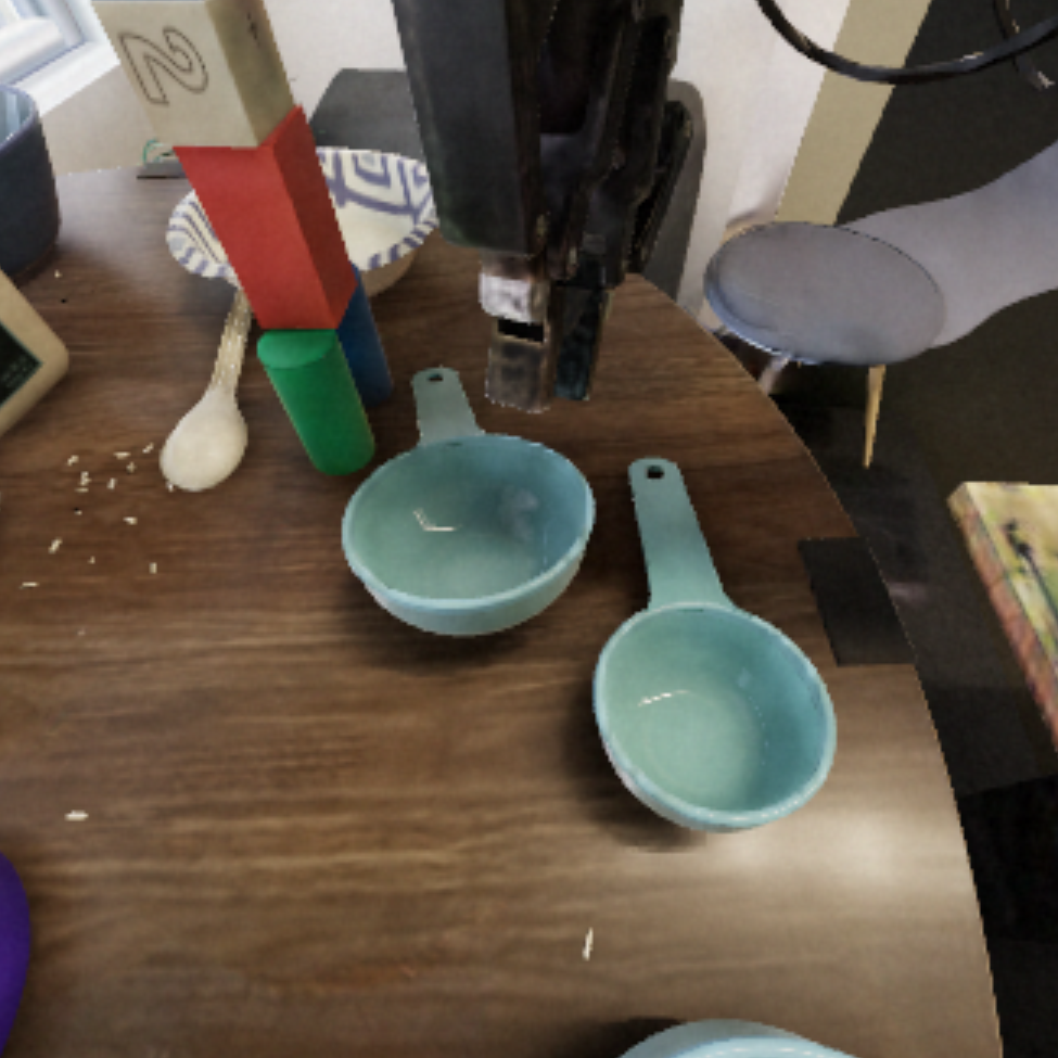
Distance between the red toy block at column 268, row 209 and the large teal measuring cup at column 512, row 555 please
1. 10.5 in
2. 5.4 in
3. 2.8 in
2
If I drew a straight line from the small teal measuring cup at column 711, row 760 to the beige spoon at column 213, row 437, how long would it be?
1. 13.8 in
2. 9.2 in
2
If you measured from the camera, would the white toy block at column 216, row 79 or the large teal measuring cup at column 512, row 555 be closer?
1. the white toy block
2. the large teal measuring cup
1
From this photo, how wide is the red toy block at column 268, row 209?
1. 4.7 in
2. 2.7 in
3. 0.9 in
4. 1.5 in
4
How long is it, the green cylinder at column 304, row 372?
1. 3.6 in
2. 5.3 in
3. 2.4 in
3
